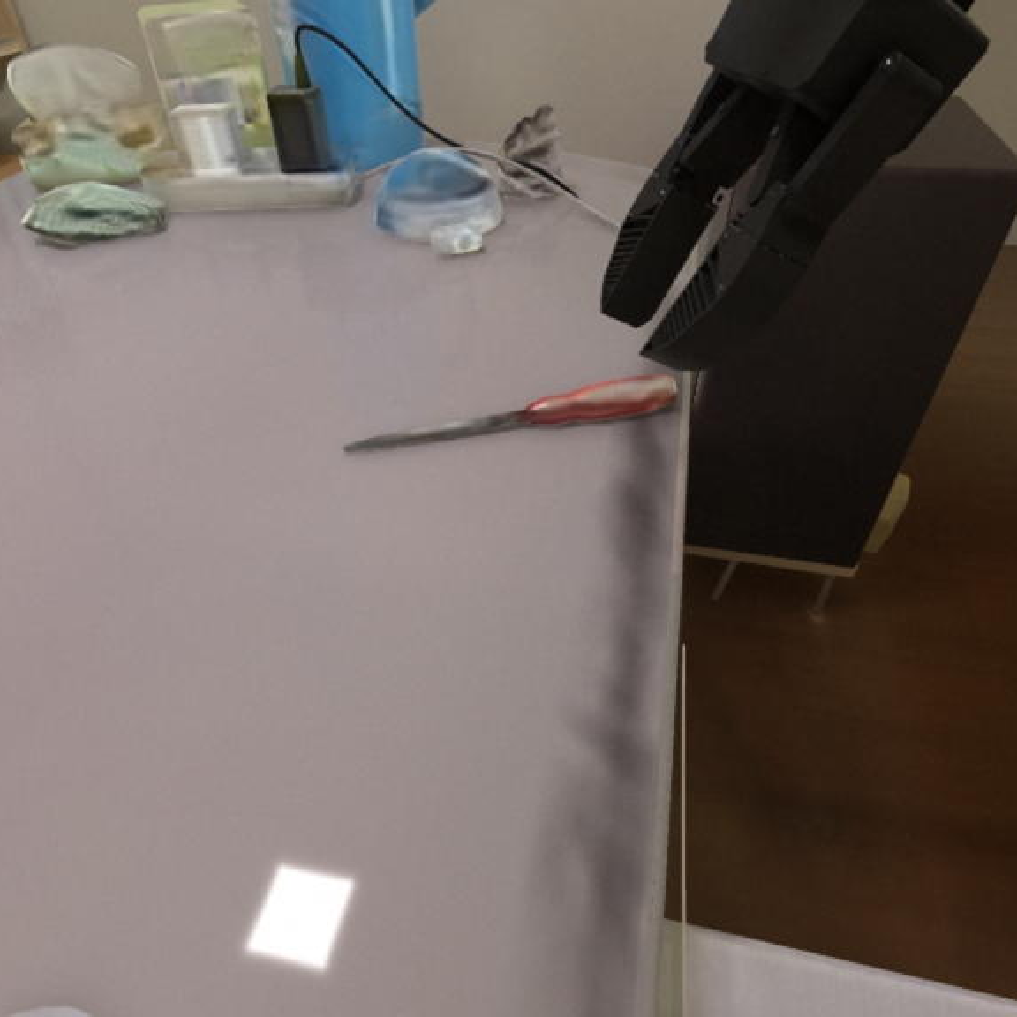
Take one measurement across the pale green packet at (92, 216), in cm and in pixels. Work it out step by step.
True size ≈ 5.1 cm
Opposite edges: (92, 182), (92, 241)
Size in pixels = 241 - 182 = 59 px
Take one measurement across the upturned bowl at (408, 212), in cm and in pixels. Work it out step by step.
True size ≈ 9.9 cm
Opposite edges: (378, 195), (499, 195)
Size in pixels = 499 - 378 = 121 px
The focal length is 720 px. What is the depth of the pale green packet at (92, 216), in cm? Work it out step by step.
Depth = focal length × true size / size in pixels = 720 × 5.1 / 59 = 62.2 cm
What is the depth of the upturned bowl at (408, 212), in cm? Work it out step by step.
Depth = focal length × true size / size in pixels = 720 × 9.9 / 121 = 58.9 cm
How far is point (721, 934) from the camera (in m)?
0.272
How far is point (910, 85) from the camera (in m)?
0.233
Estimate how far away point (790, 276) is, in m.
0.274
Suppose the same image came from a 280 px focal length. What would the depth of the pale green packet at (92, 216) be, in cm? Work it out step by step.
Depth = focal length × true size / size in pixels = 280 × 5.1 / 59 = 24.2 cm
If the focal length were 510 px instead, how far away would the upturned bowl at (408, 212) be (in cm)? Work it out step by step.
Depth = focal length × true size / size in pixels = 510 × 9.9 / 121 = 41.7 cm
